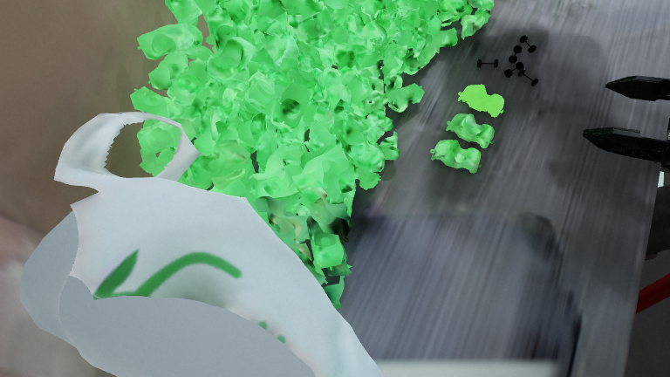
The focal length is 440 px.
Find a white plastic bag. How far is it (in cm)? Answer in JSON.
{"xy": [238, 305], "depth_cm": 23.1}
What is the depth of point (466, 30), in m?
0.690
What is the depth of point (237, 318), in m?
0.229
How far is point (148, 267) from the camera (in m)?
0.230
